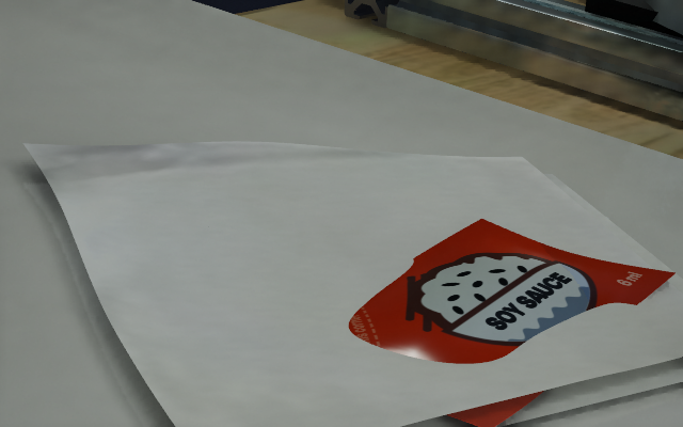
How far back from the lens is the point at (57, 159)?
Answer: 0.377 meters
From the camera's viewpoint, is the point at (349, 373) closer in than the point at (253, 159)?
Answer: yep
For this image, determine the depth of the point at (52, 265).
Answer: 0.332 meters
